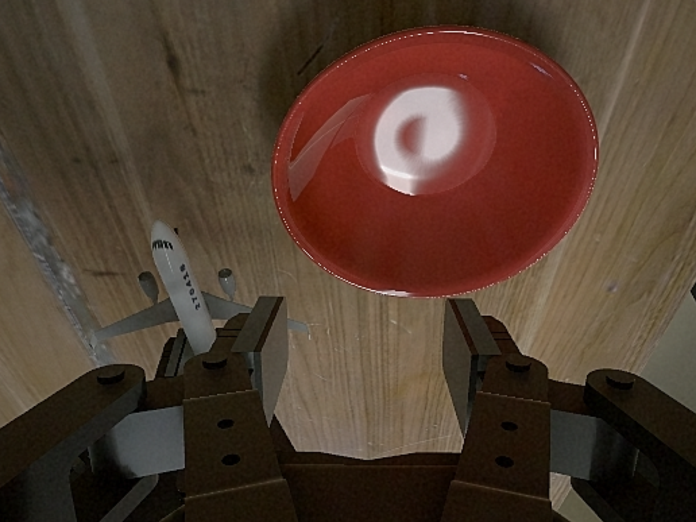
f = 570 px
How far away does pixel [560, 194] sit from the point where this was shot in cm?
Answer: From the lens, pixel [560, 194] is about 30.6 centimeters away.
Taking depth into account, what's the distance between pixel [258, 385] and the red bowl at [443, 154] in cm?
Answer: In the real scene, pixel [258, 385] and the red bowl at [443, 154] are separated by 24.5 centimeters, point to point.
Checking: how far is the white toy airplane at [178, 301] from my camera right now in cm?
Answer: The distance between the camera and the white toy airplane at [178, 301] comes out to 30.3 centimeters.
I'm checking: pixel [529, 430] further than 10 centimeters from the camera? Answer yes or no.
Answer: no
Say the depth of the red bowl at [443, 154]. Report lengths in cm.
Answer: The distance between the lens and the red bowl at [443, 154] is 33.9 centimeters.
Could you check which is nearer to the camera, pixel [687, 150] or pixel [88, 401]?
Answer: Weighing pixel [687, 150] against pixel [88, 401] for camera distance, the nearer is pixel [88, 401].
Is pixel [266, 235] more in the foreground than pixel [569, 78]? Answer yes or no.
Answer: no
What distance is pixel [258, 385] from the camera at in cm?
Answer: From where the picture was taken, pixel [258, 385] is about 12.5 centimeters away.
